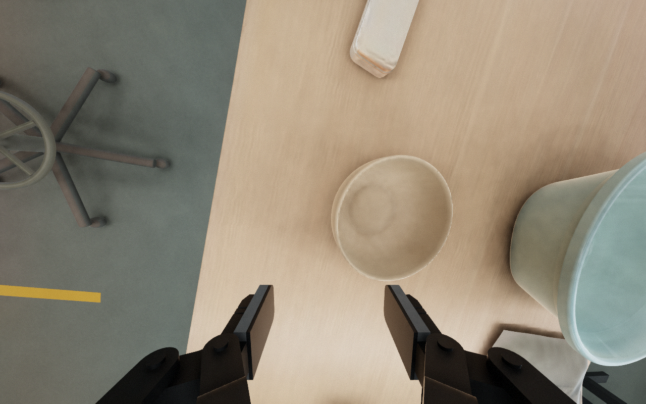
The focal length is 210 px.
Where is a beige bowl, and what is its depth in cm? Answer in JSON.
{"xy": [382, 234], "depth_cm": 20.9}
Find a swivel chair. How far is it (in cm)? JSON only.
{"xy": [31, 142], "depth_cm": 57.9}
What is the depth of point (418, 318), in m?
0.090
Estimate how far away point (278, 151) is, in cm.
18.4
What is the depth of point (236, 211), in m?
0.185
